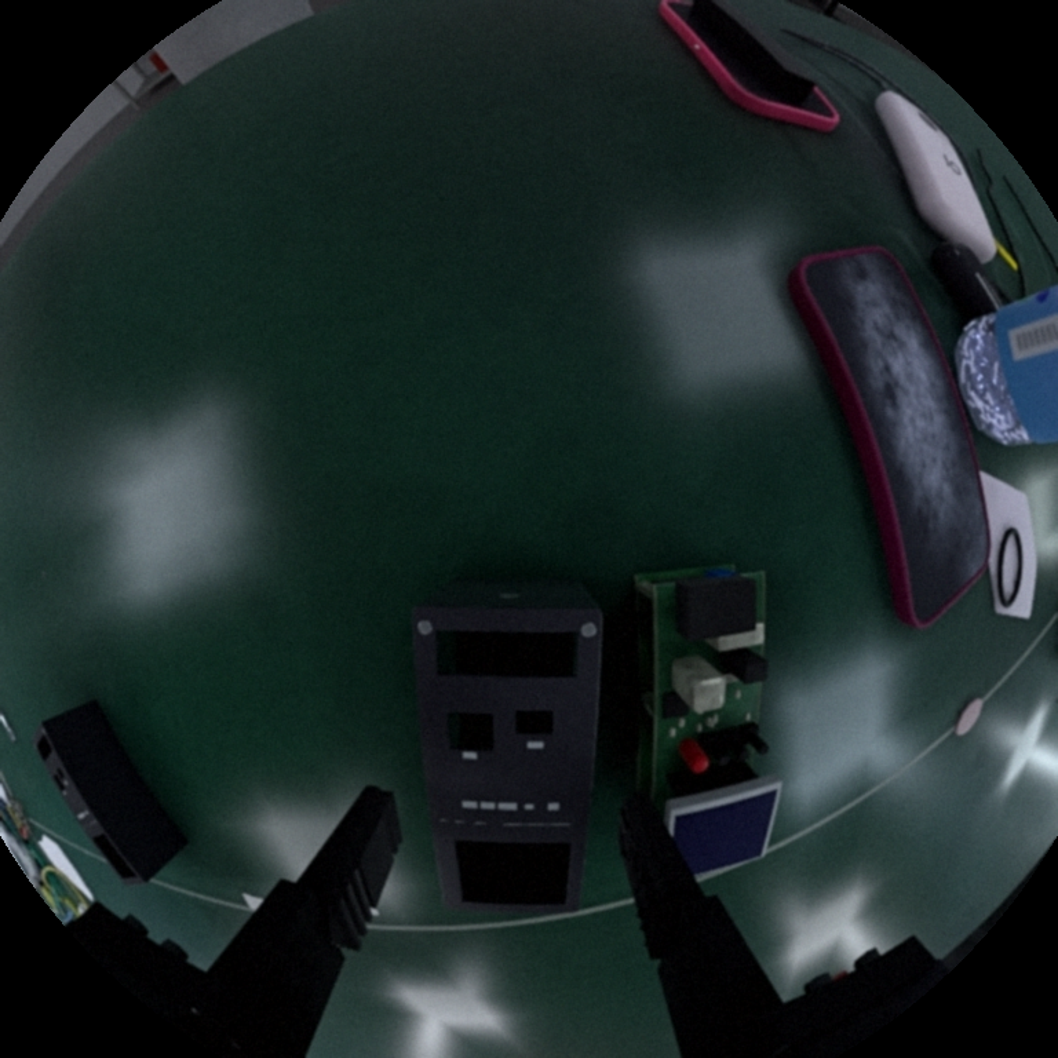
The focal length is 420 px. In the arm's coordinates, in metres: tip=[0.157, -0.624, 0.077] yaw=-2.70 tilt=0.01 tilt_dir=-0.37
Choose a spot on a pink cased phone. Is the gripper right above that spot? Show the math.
Pink cased phone: at (759, 110)
Going straight down, the gripper lands at: (506, 810)
Offset right in the picture ≈ 0.126 m
Offset up in the picture ≈ 0.288 m
Picture right, in the arm's axes = (cos(yaw), sin(yaw)) = (cos(-2.70), sin(-2.70)) = (-0.904, -0.427)
Picture up, in the arm's axes = (-sin(yaw), cos(yaw)) = (0.427, -0.904)
Move = offset right · picture right + offset up · picture up = 0.126 · (-0.904, -0.427) + 0.288 · (0.427, -0.904) = (0.009, -0.314) m
New position = tip + move = (0.157, -0.624) + (0.009, -0.314) = (0.166, -0.938) m
Length of the move = √(0.009² + (-0.314)²) = 0.314 m
Lined up (within 0.02 m)? 0.314 ≥ 0.02, so no
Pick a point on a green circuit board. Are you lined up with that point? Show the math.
Green circuit board: at (696, 699)
Going straight down, the gripper lands at: (506, 810)
Offset right in the picture ≈ 0.045 m
Offset up in the picture ≈ 0.027 m
Picture right, in the arm's axes = (cos(yaw), sin(yaw)) = (cos(-2.70), sin(-2.70)) = (-0.904, -0.427)
Picture up, in the arm's axes = (-sin(yaw), cos(yaw)) = (0.427, -0.904)
Move = offset right · picture right + offset up · picture up = 0.045 · (-0.904, -0.427) + 0.027 · (0.427, -0.904) = (-0.029, -0.044) m
New position = tip + move = (0.157, -0.624) + (-0.029, -0.044) = (0.128, -0.668) m
Length of the move = √((-0.029)² + (-0.044)²) = 0.053 m
Lined up (within 0.02 m)? 0.053 ≥ 0.02, so no
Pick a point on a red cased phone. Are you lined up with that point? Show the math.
Red cased phone: at (912, 456)
Going straight down, the gripper lands at: (506, 810)
Offset right in the picture ≈ 0.157 m
Offset up in the picture ≈ 0.096 m
Picture right, in the arm's axes = (cos(yaw), sin(yaw)) = (cos(-2.70), sin(-2.70)) = (-0.904, -0.427)
Picture up, in the arm's axes = (-sin(yaw), cos(yaw)) = (0.427, -0.904)
Move = offset right · picture right + offset up · picture up = 0.157 · (-0.904, -0.427) + 0.096 · (0.427, -0.904) = (-0.101, -0.154) m
New position = tip + move = (0.157, -0.624) + (-0.101, -0.154) = (0.056, -0.778) m
Length of the move = √((-0.101)² + (-0.154)²) = 0.184 m
Lined up (within 0.02 m)? 0.184 ≥ 0.02, so no
